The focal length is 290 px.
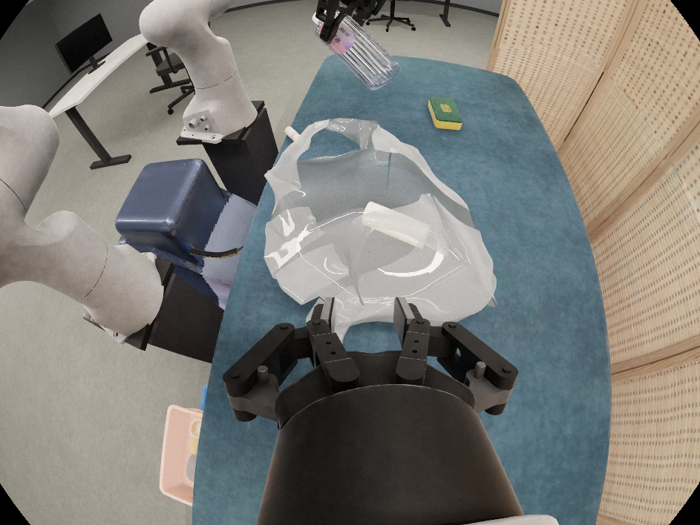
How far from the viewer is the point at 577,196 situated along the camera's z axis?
882mm

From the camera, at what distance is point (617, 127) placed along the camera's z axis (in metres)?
0.605

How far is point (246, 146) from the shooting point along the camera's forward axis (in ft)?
2.085

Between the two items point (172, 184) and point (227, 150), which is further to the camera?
point (227, 150)

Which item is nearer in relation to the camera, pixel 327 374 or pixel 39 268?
pixel 327 374

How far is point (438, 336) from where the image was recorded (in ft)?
0.508

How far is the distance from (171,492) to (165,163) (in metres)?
0.873

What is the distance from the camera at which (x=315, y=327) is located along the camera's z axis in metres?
0.157

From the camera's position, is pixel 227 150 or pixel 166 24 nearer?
pixel 166 24

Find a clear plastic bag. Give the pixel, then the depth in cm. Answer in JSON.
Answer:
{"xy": [305, 236], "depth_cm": 36.6}

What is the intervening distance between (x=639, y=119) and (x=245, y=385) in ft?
3.796

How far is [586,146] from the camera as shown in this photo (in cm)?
80.4

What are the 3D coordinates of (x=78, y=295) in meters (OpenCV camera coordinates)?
(-0.387, 0.047, 0.274)

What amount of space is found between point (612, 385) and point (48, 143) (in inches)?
52.95

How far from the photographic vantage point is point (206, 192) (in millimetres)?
592

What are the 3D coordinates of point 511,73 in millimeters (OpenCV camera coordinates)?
(607, -708, 784)

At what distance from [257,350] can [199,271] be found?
576 millimetres

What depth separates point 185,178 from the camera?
52.9 cm
